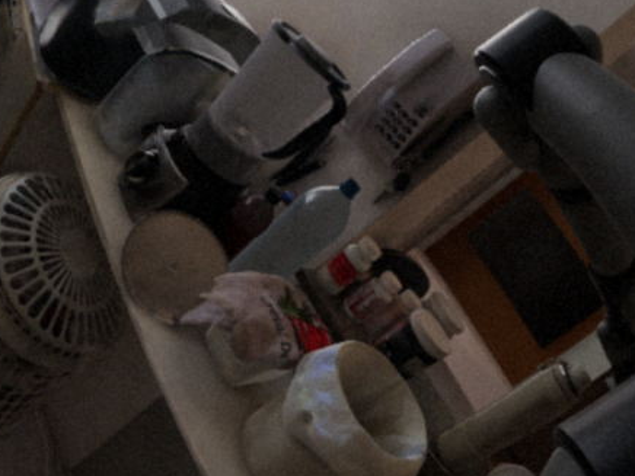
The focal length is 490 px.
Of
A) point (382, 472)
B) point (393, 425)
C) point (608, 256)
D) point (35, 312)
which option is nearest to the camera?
point (608, 256)

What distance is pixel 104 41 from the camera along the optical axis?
821 millimetres

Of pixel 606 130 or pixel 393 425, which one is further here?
pixel 393 425

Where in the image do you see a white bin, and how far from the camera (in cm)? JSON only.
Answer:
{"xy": [322, 450], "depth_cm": 52.8}

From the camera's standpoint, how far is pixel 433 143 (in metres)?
0.758

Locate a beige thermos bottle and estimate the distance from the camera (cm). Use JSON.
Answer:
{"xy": [545, 399], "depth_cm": 65.5}

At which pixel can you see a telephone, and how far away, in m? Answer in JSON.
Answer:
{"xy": [361, 109], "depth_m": 0.773}

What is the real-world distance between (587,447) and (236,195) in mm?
721

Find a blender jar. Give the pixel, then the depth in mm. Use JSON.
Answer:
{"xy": [299, 76], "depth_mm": 698}

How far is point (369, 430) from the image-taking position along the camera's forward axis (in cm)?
69.4

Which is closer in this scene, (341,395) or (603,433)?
(603,433)

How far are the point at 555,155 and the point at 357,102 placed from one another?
461mm

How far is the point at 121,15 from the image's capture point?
2.614 ft

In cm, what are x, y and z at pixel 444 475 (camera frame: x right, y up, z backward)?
(21.0, -38.1, -70.2)

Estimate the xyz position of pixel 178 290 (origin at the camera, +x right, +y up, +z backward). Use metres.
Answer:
(-0.214, -0.079, -0.720)

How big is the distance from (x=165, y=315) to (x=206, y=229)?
0.166m

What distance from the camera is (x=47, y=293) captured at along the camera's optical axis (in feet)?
2.710

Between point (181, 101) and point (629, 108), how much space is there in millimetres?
755

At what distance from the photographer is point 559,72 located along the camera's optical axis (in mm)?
268

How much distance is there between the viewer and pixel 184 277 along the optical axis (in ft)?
2.414

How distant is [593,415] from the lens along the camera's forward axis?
184 mm
